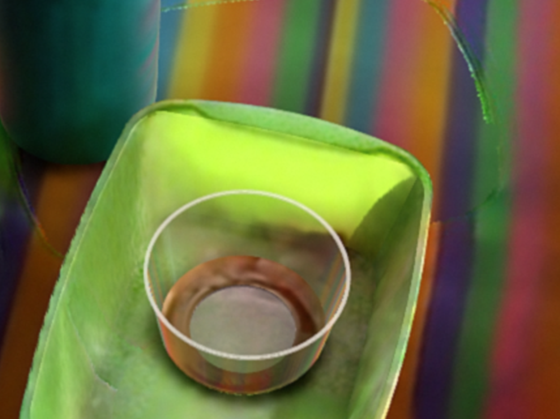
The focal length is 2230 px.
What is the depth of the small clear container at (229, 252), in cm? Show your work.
Actual size ≈ 11.2 cm
Opposite edges: (219, 192), (284, 386)
Size in pixels = √((284 − 219)² + (386 − 192)²) = 205 px
Distance = focal length × actual size / size in pixels = 2230 × 11.2 / 205 = 121.8 cm
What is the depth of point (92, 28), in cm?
118.2
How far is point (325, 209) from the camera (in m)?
1.240
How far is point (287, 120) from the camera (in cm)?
121.6
